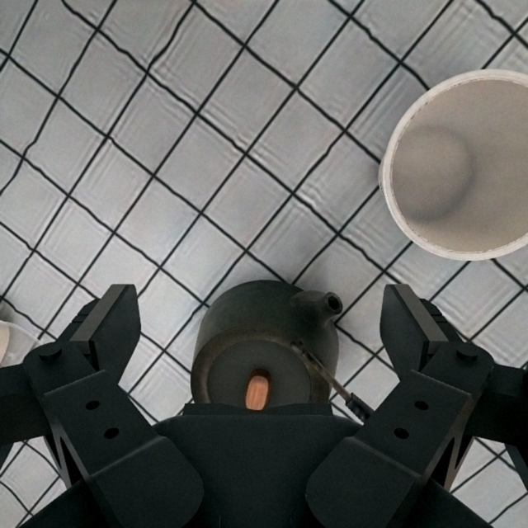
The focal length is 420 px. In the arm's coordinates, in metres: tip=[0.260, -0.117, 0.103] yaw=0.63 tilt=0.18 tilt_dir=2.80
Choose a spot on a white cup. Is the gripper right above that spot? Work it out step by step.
White cup: pixel (479, 180)
Where the gripper would land: (281, 236)
Offset right in the picture: about 0.112 m
Offset up in the picture: about 0.038 m
Picture right, in the arm's axes = (cos(yaw), sin(yaw)) = (cos(0.63), sin(0.63)) = (0.808, 0.589)
Picture up, in the arm's axes = (-sin(yaw), cos(yaw)) = (-0.589, 0.808)
Move = offset right * picture right + offset up * picture up = 0.112 * (0.808, 0.589) + 0.038 * (-0.589, 0.808) = (0.068, 0.097) m
Target = tip + move = (0.260, -0.117) + (0.068, 0.097) = (0.328, -0.020) m
Distance to move = sqrt(0.068^2 + 0.097^2) = 0.118 m
Lined up (within 0.02 m)? 0.118 >= 0.02, so no
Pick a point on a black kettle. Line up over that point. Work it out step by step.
Black kettle: pixel (234, 310)
Where the gripper would land: (281, 236)
Offset right in the picture: about -0.024 m
Offset up in the picture: about -0.038 m
Picture right, in the arm's axes = (cos(yaw), sin(yaw)) = (cos(0.63), sin(0.63)) = (0.808, 0.589)
Picture up, in the arm's axes = (-sin(yaw), cos(yaw)) = (-0.589, 0.808)
Move = offset right * picture right + offset up * picture up = -0.024 * (0.808, 0.589) + (-0.038) * (-0.589, 0.808) = (0.003, -0.045) m
Target = tip + move = (0.260, -0.117) + (0.003, -0.045) = (0.263, -0.162) m
Distance to move = sqrt(0.003^2 + (-0.045)^2) = 0.045 m
Already lined up (within 0.02 m)? 0.045 >= 0.02, so no
